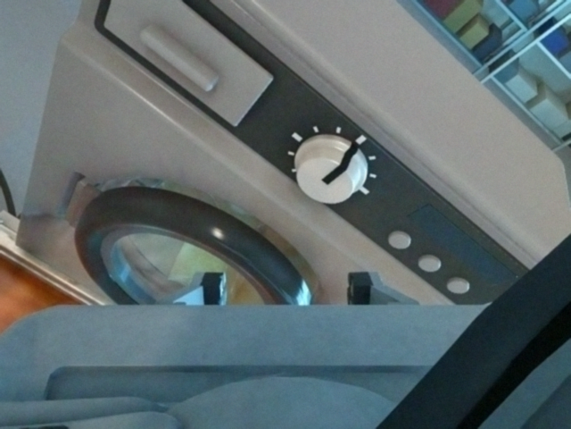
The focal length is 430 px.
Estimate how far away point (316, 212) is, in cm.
32.8
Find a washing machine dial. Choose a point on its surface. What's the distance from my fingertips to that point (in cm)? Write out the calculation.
Where the fingertips would meet: pixel (286, 283), depth: about 22.3 cm
Washing machine dial: pixel (325, 155), depth: about 27.0 cm
Ahead = object depth - fingertip depth = 27.0 - 22.3 = 4.7 cm
Right of the fingertips: about 2.4 cm
Down from the fingertips: about -7.2 cm
Distance = sqrt(ahead^2 + right^2 + down^2) = sqrt(4.7^2 + 2.4^2 + (-7.2)^2) = 8.9 cm
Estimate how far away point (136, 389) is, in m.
0.13
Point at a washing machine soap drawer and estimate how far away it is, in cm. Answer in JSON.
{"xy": [202, 72], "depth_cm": 25.9}
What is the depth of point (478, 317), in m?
0.02
